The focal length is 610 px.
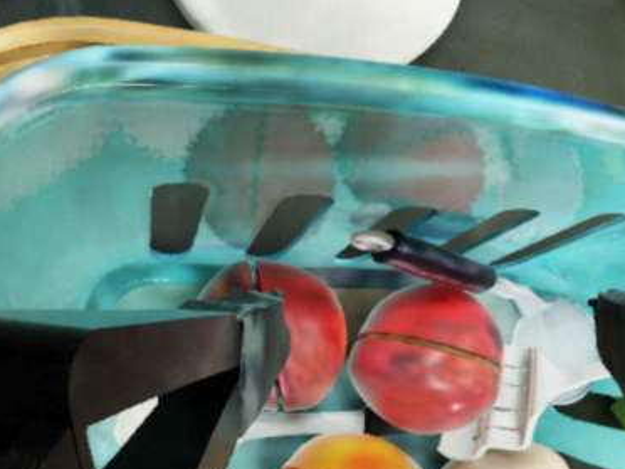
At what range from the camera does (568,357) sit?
9.06 inches

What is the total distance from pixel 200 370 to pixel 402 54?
18.1 centimetres

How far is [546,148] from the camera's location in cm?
12.2

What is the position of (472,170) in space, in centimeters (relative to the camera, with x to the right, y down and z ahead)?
(3.7, -1.5, 13.5)

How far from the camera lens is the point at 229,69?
0.096m

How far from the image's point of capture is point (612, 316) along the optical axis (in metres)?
0.105

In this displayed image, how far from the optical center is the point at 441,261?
0.191 m

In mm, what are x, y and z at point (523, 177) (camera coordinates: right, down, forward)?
(51, -14, 140)

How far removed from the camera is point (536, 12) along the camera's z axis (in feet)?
0.888

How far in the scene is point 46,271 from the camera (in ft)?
0.495

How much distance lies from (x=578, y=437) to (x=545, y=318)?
5.4 centimetres

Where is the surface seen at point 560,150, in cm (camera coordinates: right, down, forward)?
(5.4, -1.8, 12.3)

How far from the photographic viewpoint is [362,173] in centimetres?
13.6

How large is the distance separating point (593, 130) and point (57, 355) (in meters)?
0.108

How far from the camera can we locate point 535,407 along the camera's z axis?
19.6 cm

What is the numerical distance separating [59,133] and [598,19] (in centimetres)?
28.5
